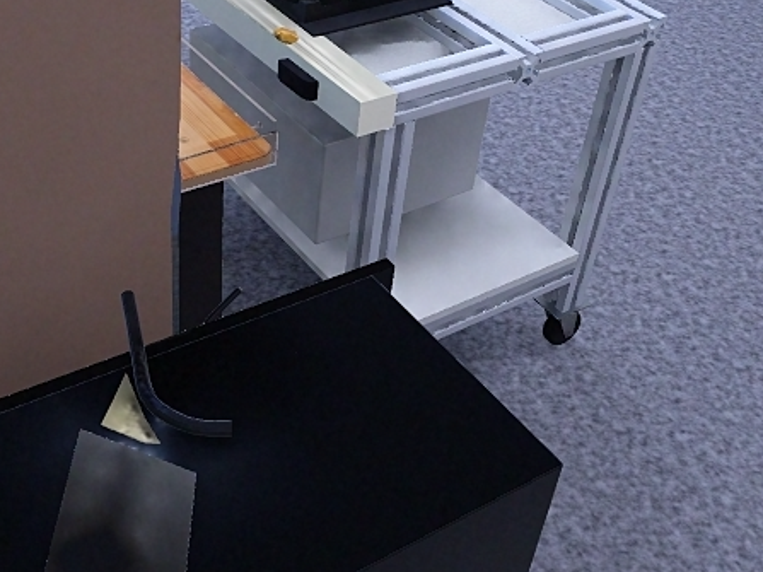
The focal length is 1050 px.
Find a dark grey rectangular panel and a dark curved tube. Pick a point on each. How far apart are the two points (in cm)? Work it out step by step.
Dark grey rectangular panel: pixel (145, 526), depth ≈ 58.3 cm
Dark curved tube: pixel (161, 412), depth ≈ 64.1 cm
Offset across the image ≈ 5.3 cm
Depth offset = 64.1 - 58.3 = 5.8 cm
Straight-line distance = sqrt(offset across the image^2 + depth offset^2) = sqrt(5.3^2 + 5.8^2) = 7.9 cm
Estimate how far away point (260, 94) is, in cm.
138.8
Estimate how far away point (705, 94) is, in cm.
217.8
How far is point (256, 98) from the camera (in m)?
1.399
